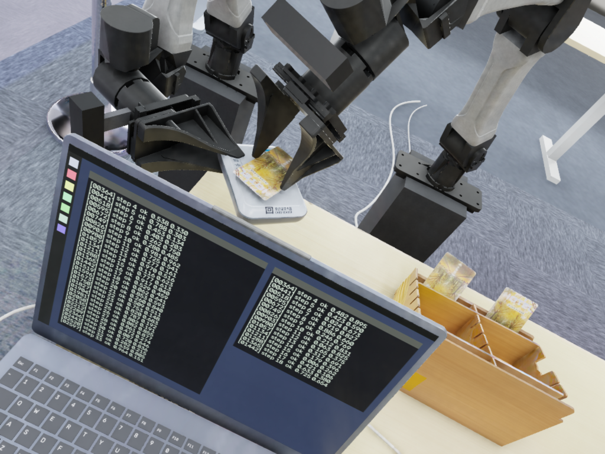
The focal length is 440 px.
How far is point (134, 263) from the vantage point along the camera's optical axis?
39.9 cm

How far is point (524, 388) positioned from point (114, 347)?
45.5 cm

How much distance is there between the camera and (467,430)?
1.939 feet

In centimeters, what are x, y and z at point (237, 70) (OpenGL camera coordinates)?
(-13.2, 31.5, -88.5)

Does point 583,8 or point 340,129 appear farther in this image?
point 583,8

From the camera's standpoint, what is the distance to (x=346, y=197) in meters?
1.96

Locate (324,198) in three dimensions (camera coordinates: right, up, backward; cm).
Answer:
(9.6, 12.4, -190.4)

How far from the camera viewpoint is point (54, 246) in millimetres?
409

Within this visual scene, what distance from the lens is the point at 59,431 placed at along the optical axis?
420 mm

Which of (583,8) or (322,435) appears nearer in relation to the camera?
(322,435)

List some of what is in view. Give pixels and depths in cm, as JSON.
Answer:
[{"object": "brown wooden compartment box", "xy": [481, 366], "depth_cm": 50.2}, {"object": "card", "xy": [263, 169], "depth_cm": 53.2}]

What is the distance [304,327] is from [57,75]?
188.2 cm

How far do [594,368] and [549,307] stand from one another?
1365 mm

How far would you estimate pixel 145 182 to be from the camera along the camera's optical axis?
0.36m

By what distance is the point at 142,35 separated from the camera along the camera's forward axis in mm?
503

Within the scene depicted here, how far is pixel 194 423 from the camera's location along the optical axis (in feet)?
1.53

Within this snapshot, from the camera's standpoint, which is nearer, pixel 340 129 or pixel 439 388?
pixel 340 129

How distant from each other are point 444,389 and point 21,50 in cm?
208.0
